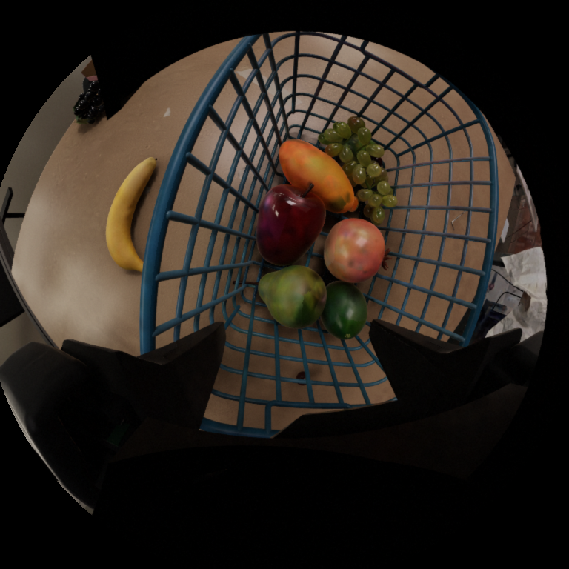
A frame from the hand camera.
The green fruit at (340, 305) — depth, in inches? 8.5 inches
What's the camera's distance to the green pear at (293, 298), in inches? 7.8 inches
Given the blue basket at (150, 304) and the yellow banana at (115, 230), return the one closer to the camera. the blue basket
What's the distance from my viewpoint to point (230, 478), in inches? 0.6 inches
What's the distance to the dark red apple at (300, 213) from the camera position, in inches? 7.0 inches
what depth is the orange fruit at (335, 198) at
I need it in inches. 8.1 inches
